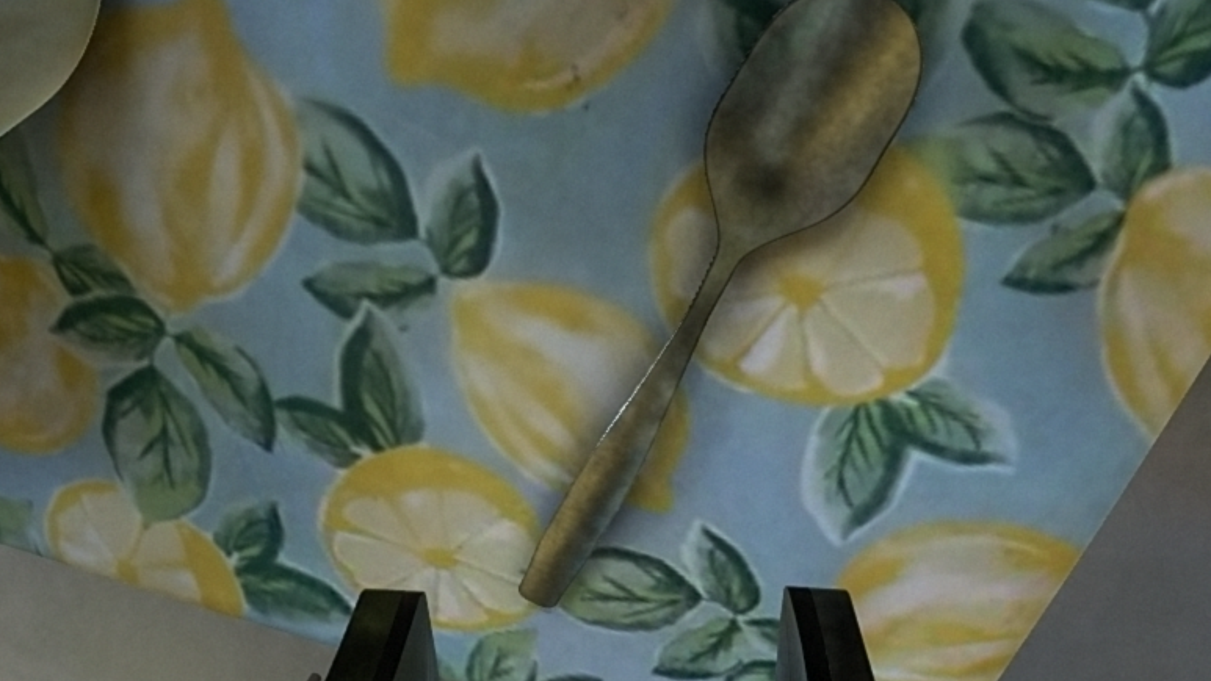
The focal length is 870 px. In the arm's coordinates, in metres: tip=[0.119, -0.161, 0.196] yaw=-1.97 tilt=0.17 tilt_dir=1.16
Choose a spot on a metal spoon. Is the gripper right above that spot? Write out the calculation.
Metal spoon: at (809, 85)
Spot straight below the gripper: (700, 290)
Error right in the picture ≈ 0.022 m
Error up in the picture ≈ 0.048 m
Picture right, in the arm's axes = (cos(yaw), sin(yaw)) = (cos(-1.97), sin(-1.97)) = (-0.389, -0.921)
Picture up, in the arm's axes = (-sin(yaw), cos(yaw)) = (0.921, -0.389)
Move = error right * picture right + error up * picture up = 0.022 * (-0.389, -0.921) + 0.048 * (0.921, -0.389) = (0.036, -0.039) m
Target = tip + move = (0.119, -0.161) + (0.036, -0.039) = (0.155, -0.200) m
Length of the move = sqrt(0.036^2 + (-0.039)^2) = 0.053 m
Lined up (within 0.02 m)? 0.053 >= 0.02, so no
